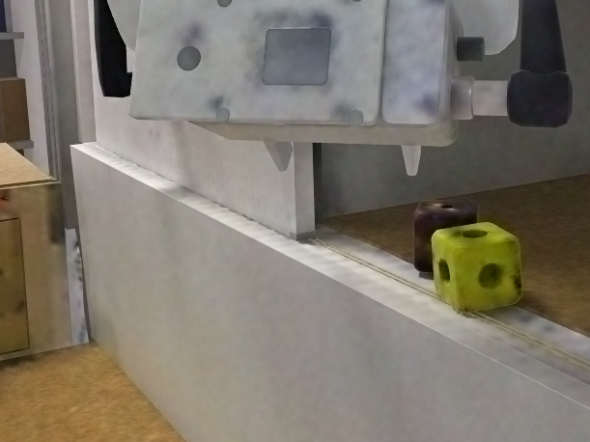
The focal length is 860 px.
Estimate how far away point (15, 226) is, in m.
0.998
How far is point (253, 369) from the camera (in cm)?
63.2
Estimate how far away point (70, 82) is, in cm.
104.1
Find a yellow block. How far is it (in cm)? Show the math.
Position in the image: (463, 277)
Edge pixels: (474, 223), (480, 310)
Apparent size = sqrt((480 - 474)**2 + (310 - 223)**2) = 87 px
Actual size ~ 4.9 cm
Distance = focal length * actual size / apparent size = 860 * 4.9 / 87 = 48.4 cm
